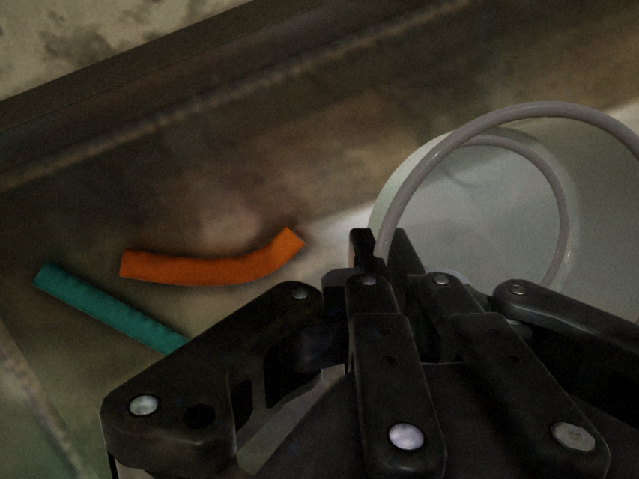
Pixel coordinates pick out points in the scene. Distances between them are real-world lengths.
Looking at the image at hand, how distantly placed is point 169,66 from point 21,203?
6.29 inches

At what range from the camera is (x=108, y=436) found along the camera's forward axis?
0.08 meters

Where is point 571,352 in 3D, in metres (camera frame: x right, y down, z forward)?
(0.063, 0.028, 0.119)

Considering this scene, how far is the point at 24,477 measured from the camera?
262mm

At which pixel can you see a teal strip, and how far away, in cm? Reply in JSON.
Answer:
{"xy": [144, 327], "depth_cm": 28.0}

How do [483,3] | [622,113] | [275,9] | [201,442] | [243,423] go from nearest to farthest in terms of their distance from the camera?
[201,442] < [243,423] < [275,9] < [483,3] < [622,113]

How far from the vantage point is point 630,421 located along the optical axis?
0.11 meters

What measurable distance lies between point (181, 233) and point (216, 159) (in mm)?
48

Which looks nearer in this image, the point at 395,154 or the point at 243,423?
the point at 243,423

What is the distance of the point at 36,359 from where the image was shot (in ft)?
0.93

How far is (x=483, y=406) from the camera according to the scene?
86mm

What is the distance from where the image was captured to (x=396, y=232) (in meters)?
0.16

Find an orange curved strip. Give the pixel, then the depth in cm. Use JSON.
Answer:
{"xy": [245, 263], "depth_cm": 27.4}

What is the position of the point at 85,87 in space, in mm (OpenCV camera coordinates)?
(-64, -42, 129)

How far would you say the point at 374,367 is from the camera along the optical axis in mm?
85

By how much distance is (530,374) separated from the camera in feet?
0.28

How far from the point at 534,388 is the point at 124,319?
0.813ft

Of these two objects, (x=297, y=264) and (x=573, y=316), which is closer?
(x=573, y=316)

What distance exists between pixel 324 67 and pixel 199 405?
21.7cm
